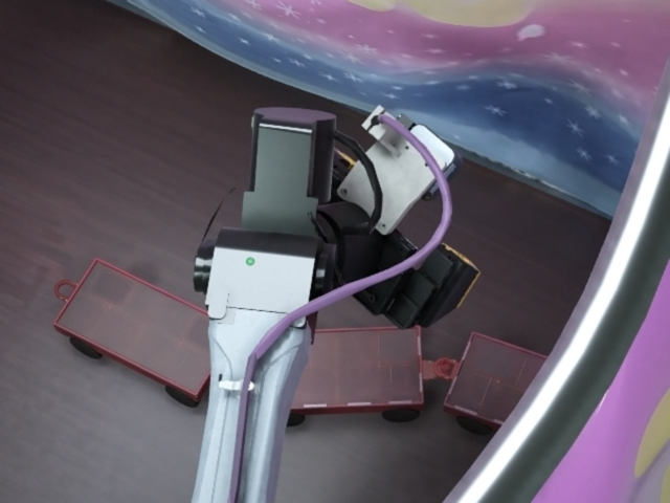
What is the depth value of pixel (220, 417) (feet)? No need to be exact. 4
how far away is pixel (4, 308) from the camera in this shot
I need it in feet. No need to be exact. 6
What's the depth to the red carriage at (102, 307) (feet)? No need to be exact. 6
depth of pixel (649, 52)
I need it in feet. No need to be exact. 5
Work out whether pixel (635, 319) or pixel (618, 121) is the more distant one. pixel (618, 121)
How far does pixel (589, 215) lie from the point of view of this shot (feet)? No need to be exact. 6
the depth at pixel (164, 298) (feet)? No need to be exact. 6
